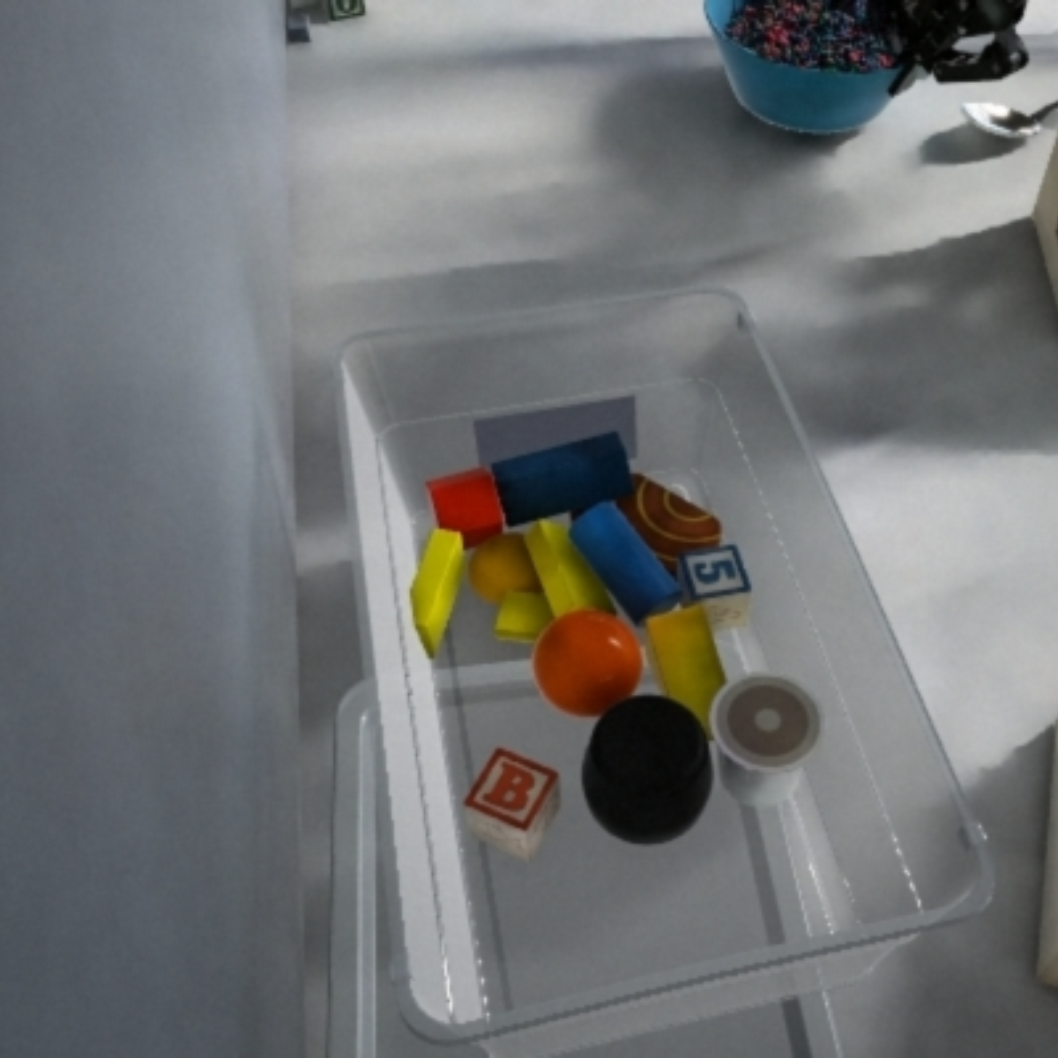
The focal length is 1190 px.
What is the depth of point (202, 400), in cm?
45.0
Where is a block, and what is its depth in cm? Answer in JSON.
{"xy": [511, 802], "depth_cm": 49.4}
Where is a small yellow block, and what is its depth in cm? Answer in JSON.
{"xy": [527, 612], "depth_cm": 57.6}
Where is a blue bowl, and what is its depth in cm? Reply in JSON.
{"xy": [847, 109], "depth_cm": 86.8}
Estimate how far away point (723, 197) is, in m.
0.854
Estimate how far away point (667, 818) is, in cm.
49.6
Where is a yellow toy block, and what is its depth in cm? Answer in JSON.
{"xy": [435, 583], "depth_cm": 56.8}
